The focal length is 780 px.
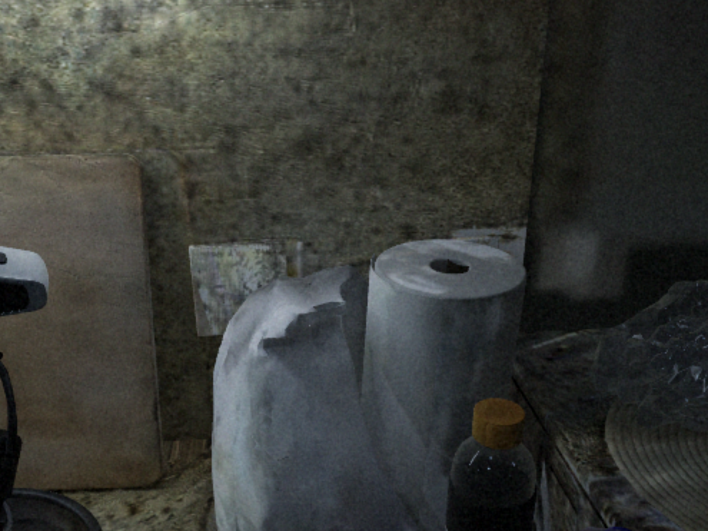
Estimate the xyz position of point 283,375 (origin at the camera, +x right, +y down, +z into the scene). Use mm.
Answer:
(-66, 103, 728)

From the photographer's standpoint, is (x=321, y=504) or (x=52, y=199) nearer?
(x=321, y=504)

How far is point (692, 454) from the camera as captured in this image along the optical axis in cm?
76.1

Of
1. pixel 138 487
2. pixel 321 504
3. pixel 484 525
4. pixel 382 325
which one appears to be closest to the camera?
pixel 484 525

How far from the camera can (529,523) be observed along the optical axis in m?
0.667

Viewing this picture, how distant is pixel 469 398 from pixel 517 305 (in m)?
0.101

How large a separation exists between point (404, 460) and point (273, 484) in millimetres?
155

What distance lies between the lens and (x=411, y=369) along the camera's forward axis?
2.478 ft

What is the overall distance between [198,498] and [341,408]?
24.0 centimetres

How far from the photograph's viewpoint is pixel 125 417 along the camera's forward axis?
0.866 m

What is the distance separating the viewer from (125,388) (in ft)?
2.820

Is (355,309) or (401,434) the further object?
(355,309)

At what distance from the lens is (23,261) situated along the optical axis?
521 mm

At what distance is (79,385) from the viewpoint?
85.4cm

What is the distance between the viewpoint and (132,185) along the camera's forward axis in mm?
816

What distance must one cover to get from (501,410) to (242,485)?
247 millimetres

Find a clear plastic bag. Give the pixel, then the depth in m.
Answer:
(684, 369), 0.769 m

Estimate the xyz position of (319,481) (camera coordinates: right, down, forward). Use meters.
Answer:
(-0.032, 0.199, 0.719)
